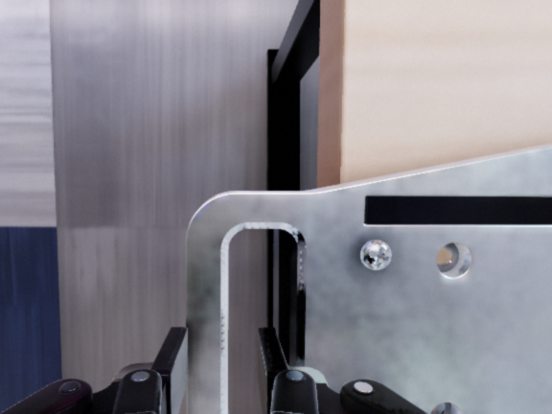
To line the hand up with pixel column 406, row 30, how far left or right, and how far up or down, in meters? Answer: Right 0.083 m / up 0.140 m.
To line the hand up with pixel column 427, row 37, how far left or right, and how far up or down, in meters? Answer: Right 0.093 m / up 0.137 m.
How far ahead, along the approach direction, is pixel column 406, row 30 from the gripper fingers, in meters? Answer: ~0.019 m.
How much farther forward along the tool axis is pixel column 427, row 37 than the fingertips, in meters? Answer: ~0.019 m.
